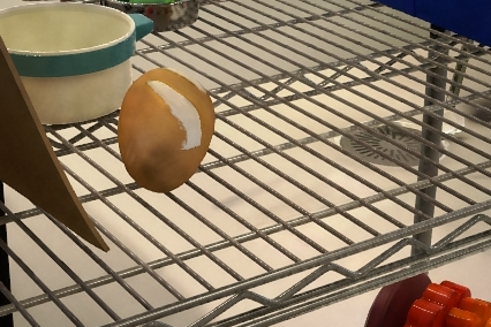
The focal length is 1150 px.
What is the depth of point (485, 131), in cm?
263.4
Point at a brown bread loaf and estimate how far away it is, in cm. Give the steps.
Position in the image: (150, 109)
Edges: (118, 115), (209, 145)
Span in the image = sqrt((209 - 118)**2 + (145 - 115)**2) = 96 px
Actual span ~ 6.3 cm
Distance from the camera = focal length * actual span / span in the image = 1150 * 6.3 / 96 = 75.5 cm
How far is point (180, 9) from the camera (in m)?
1.050
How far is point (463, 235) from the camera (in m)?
2.178
